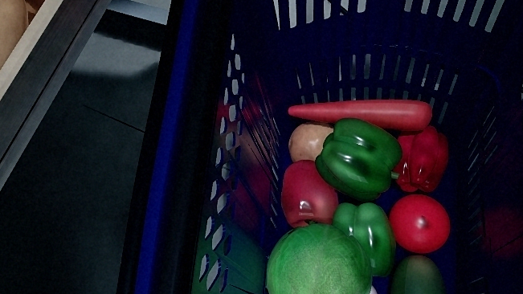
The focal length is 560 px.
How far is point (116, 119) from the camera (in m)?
0.808
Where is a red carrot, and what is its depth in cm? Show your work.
Location: (397, 120)
Edge pixels: (290, 115), (432, 115)
Apparent size = 432 - 290 = 142 px
True size ≈ 16.0 cm
Distance = focal length * true size / apparent size = 560 * 16.0 / 142 = 63.1 cm
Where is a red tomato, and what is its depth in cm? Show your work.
Location: (419, 219)
Edge pixels: (410, 194), (429, 252)
Apparent size = sqrt((429 - 410)^2 + (252 - 194)^2) = 61 px
True size ≈ 6.7 cm
Distance = focal length * true size / apparent size = 560 * 6.7 / 61 = 61.5 cm
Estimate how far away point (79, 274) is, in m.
0.720
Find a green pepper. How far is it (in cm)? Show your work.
Location: (359, 141)
Edge pixels: (323, 141), (398, 178)
Apparent size = sqrt((398 - 323)^2 + (178 - 141)^2) = 84 px
True size ≈ 9.3 cm
Distance = focal length * true size / apparent size = 560 * 9.3 / 84 = 62.0 cm
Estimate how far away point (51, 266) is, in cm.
72.9
